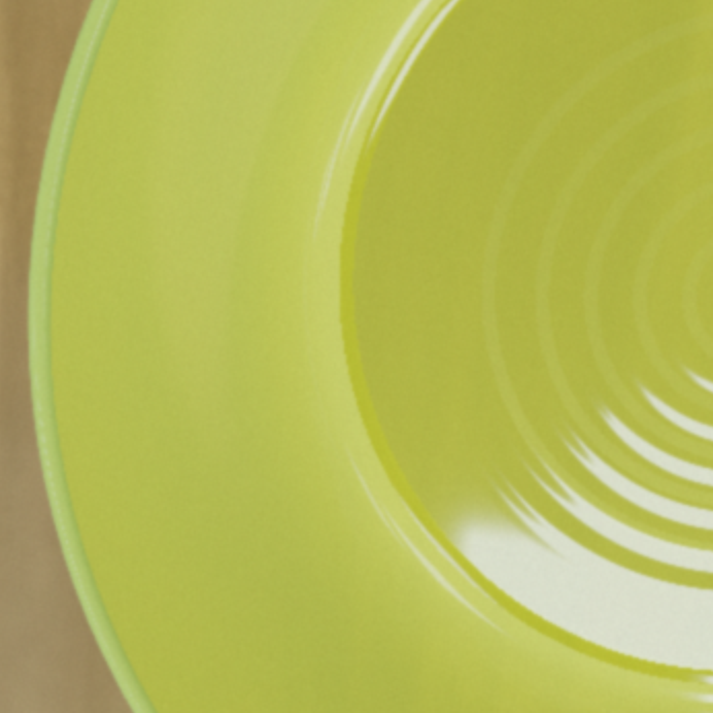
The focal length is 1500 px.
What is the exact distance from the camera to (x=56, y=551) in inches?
6.56

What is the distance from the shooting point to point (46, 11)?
0.156 m

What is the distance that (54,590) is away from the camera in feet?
0.549

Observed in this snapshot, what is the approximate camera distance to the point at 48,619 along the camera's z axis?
0.552 ft

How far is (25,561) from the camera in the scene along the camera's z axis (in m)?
0.167
